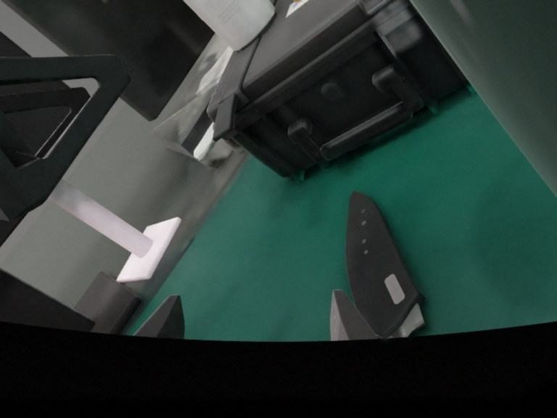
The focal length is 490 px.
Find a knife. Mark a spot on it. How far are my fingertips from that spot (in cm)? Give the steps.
Where the fingertips would meet: at (256, 307), depth ≈ 14.5 cm
Knife: at (374, 249), depth ≈ 36.6 cm
Forward = object depth - fingertip depth = 36.6 - 14.5 = 22.1 cm
Right of the fingertips ≈ 7.9 cm
Down from the fingertips ≈ 0.1 cm
Distance = √(forward² + right² + down²) = √(22.1² + 7.9² + 0.1²) = 23.5 cm
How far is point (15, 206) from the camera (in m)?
0.202
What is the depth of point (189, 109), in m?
0.866
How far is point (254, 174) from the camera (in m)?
0.620
